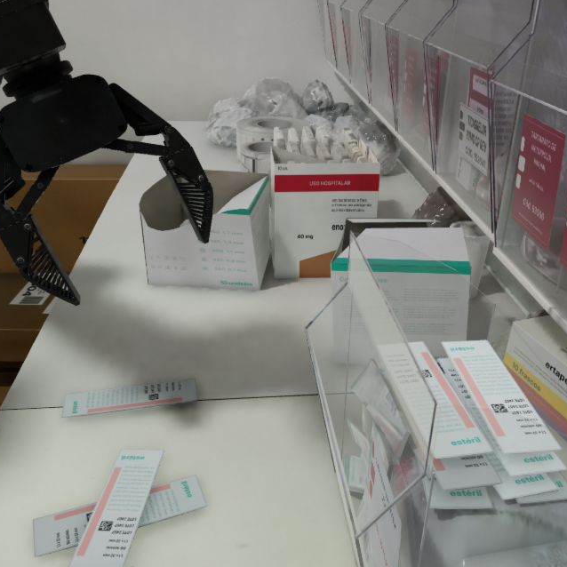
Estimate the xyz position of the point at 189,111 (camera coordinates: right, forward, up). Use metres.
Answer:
(-0.251, 1.715, 0.464)

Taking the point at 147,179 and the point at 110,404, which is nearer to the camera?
the point at 110,404

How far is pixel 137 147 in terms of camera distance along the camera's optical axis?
0.475 metres

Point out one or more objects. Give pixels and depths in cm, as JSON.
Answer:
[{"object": "flat rectangular medical packet", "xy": [124, 492], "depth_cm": 48.6}]

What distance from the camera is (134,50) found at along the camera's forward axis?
1.639 meters

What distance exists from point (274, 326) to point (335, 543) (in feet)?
1.063

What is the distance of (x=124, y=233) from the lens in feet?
3.288

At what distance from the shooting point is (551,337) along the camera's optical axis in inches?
23.04

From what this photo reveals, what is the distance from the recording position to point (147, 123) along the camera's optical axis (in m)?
0.480

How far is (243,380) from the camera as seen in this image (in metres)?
0.645

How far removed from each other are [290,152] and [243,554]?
0.564 meters

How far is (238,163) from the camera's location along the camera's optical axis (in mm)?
1361

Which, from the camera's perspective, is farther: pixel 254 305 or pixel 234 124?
pixel 234 124

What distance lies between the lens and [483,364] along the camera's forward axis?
434mm

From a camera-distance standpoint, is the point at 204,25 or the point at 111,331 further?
the point at 204,25

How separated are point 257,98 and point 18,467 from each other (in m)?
1.220

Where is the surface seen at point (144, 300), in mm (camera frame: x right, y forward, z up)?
(-175, 802, -23)

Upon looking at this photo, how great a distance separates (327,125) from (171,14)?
1.776ft
